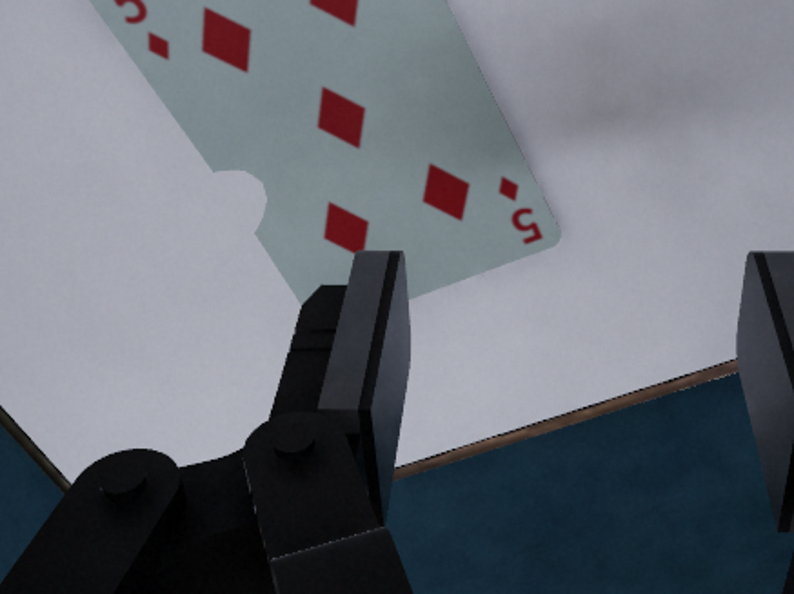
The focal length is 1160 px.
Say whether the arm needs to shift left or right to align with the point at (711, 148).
right
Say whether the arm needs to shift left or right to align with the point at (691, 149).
right
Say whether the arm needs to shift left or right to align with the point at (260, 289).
left
